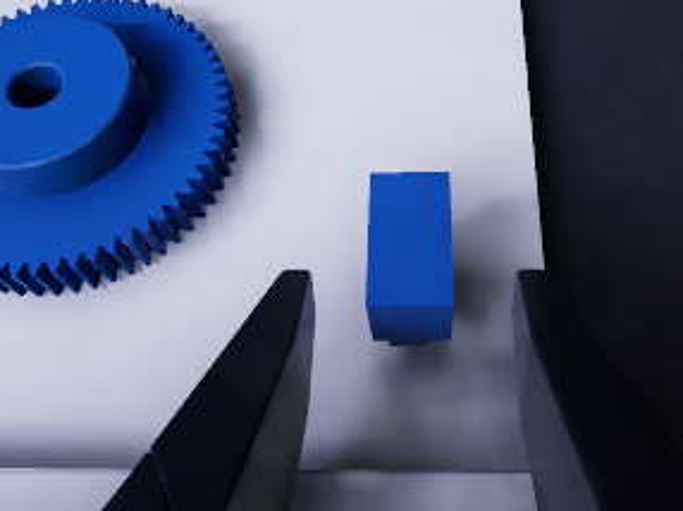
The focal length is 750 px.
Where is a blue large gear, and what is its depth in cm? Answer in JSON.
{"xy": [63, 182], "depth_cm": 12.8}
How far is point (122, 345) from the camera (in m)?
0.127
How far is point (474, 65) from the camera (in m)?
0.157
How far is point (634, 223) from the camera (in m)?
0.145
